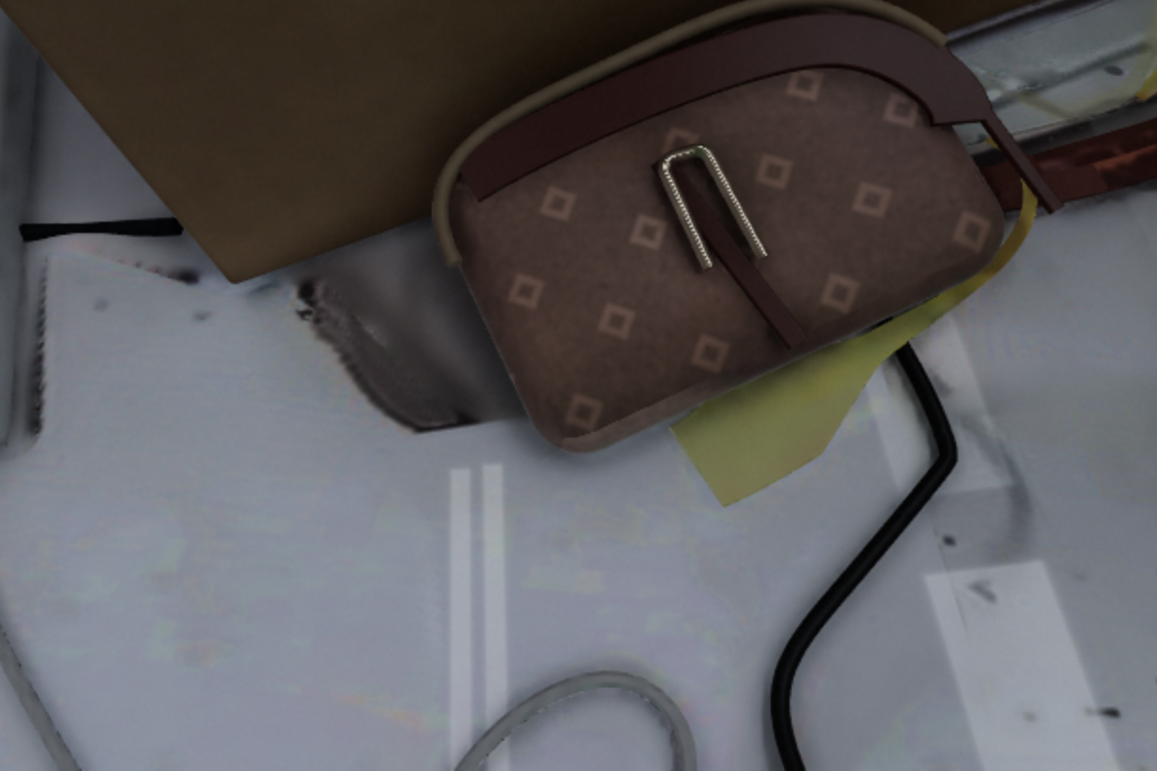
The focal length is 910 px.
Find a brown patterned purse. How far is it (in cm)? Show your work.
Location: (870, 211)
Edge pixels: (479, 312), (978, 80)
Apparent size = √((978 - 479)² + (312 - 80)²) = 550 px
Real size ≈ 18.9 cm
Distance = focal length × real size / apparent size = 910 × 18.9 / 550 = 31.3 cm
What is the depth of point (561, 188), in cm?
33.1
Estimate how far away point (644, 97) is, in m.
0.329
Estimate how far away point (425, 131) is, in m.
0.357
